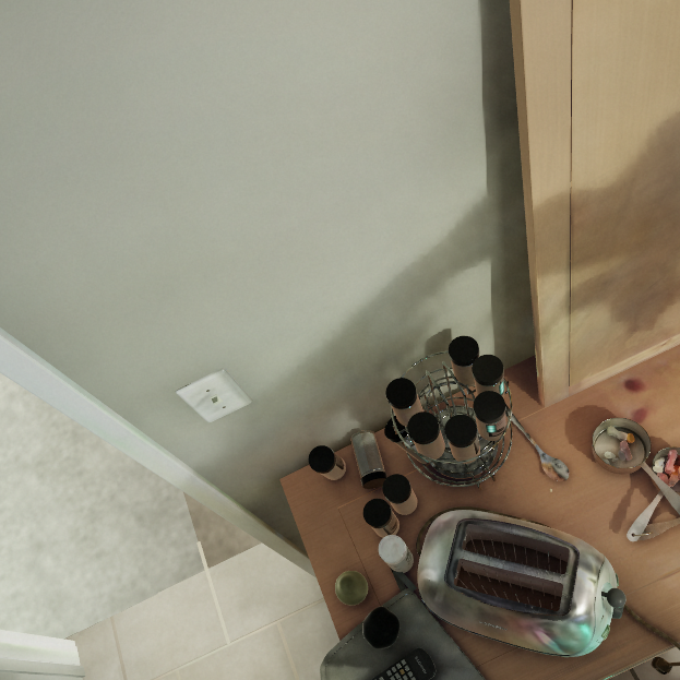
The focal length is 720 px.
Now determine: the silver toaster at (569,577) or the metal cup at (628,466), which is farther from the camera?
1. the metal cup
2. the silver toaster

1

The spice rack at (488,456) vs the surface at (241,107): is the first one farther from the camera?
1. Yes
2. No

1

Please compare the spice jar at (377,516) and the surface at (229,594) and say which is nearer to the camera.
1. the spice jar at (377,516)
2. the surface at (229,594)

1

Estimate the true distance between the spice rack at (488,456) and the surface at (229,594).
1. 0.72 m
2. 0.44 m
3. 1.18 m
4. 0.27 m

3

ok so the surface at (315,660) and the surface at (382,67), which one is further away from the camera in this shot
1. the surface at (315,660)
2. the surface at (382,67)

1

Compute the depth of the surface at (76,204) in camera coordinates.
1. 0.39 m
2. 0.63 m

2

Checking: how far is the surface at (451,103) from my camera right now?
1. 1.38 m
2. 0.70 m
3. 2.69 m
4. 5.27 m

2

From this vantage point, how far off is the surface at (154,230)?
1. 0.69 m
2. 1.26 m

1

